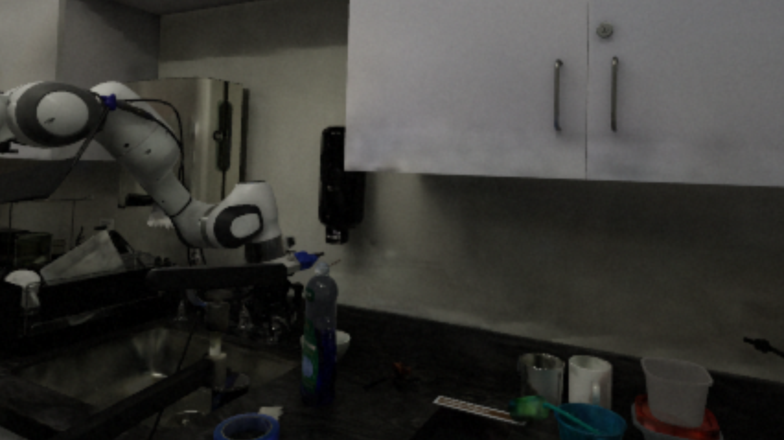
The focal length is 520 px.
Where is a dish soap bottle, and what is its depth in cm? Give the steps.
Position in the image: (321, 330)
Edge pixels: (316, 408), (325, 261)
Apparent size = √((325 − 316)² + (408 − 261)²) = 147 px
True size ≈ 27.4 cm
Distance = focal length × true size / apparent size = 520 × 27.4 / 147 = 96.9 cm
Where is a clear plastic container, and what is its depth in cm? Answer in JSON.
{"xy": [689, 387], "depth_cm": 85.1}
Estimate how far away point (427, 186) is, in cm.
125.7
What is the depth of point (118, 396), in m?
1.34
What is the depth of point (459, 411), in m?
1.00
